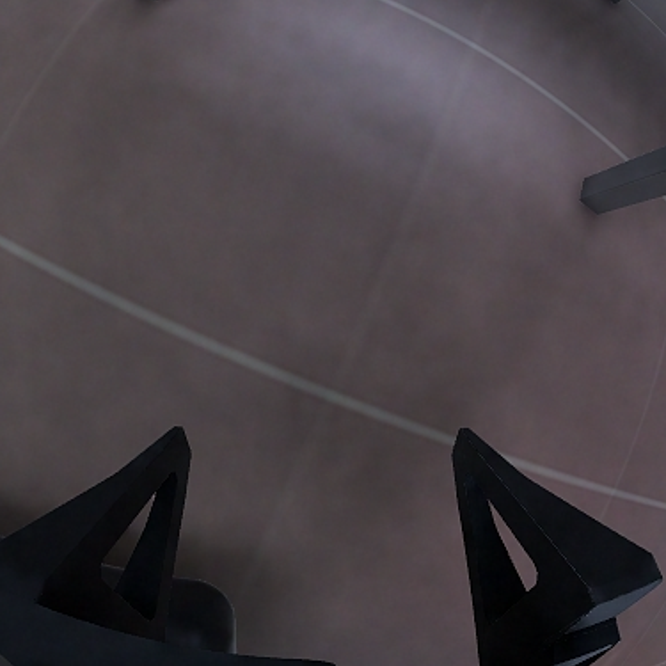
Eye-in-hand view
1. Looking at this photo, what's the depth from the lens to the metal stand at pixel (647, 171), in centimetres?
20
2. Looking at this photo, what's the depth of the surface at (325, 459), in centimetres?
25
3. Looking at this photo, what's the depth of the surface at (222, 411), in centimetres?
24
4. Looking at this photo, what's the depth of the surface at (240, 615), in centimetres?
25
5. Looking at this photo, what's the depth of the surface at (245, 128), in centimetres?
23
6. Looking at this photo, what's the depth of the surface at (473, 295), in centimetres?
27
